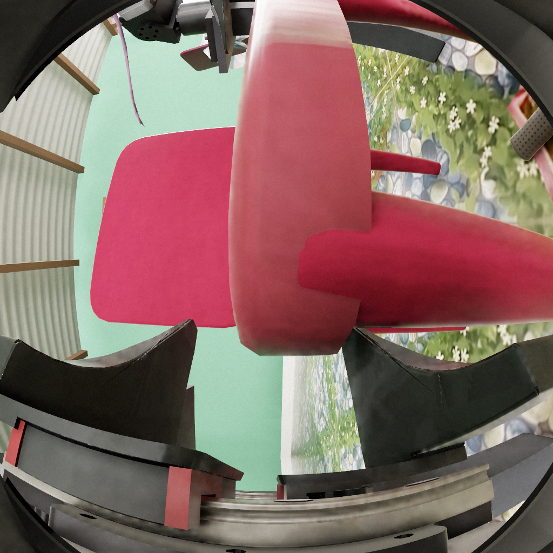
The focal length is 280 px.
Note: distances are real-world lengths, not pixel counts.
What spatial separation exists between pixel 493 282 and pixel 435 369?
0.035 m

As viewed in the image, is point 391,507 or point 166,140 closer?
point 391,507

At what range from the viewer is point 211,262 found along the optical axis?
32.5 cm

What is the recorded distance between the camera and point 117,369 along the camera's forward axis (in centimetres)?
7.1

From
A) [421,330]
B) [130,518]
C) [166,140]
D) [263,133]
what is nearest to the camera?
[130,518]

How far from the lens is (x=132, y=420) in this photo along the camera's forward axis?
75 millimetres

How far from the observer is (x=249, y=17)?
283 mm

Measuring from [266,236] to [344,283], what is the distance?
0.023 metres

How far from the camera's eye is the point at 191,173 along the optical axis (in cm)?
36.0

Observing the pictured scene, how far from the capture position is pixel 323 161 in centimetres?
6.6

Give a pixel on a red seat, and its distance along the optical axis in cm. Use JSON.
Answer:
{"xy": [256, 235], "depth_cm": 6.8}

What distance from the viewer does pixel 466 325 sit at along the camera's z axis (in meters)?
0.084

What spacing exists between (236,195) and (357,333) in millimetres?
82

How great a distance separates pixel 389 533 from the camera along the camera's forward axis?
0.022m

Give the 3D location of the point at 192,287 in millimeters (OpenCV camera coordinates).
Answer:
(-101, 13, 322)

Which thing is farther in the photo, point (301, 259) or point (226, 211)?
point (226, 211)

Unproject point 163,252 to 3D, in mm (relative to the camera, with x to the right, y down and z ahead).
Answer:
(-147, -31, 339)
